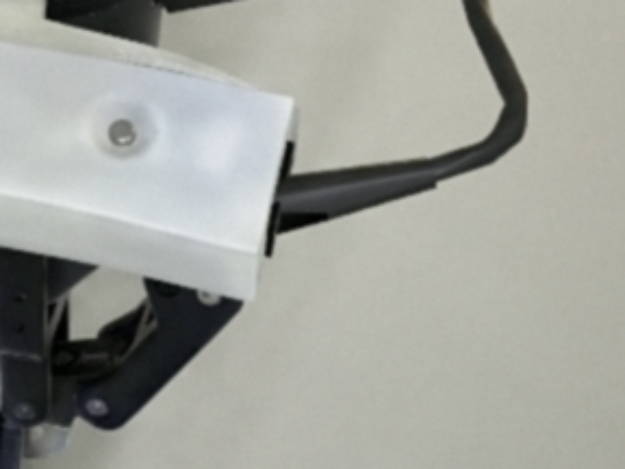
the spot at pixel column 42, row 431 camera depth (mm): 661
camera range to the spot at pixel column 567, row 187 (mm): 947
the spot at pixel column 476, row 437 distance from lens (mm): 870
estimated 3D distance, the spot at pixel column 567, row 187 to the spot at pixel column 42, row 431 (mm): 333
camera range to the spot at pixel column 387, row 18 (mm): 995
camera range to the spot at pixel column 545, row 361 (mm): 894
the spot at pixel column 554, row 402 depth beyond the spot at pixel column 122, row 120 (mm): 368
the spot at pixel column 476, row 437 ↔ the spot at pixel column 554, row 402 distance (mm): 31
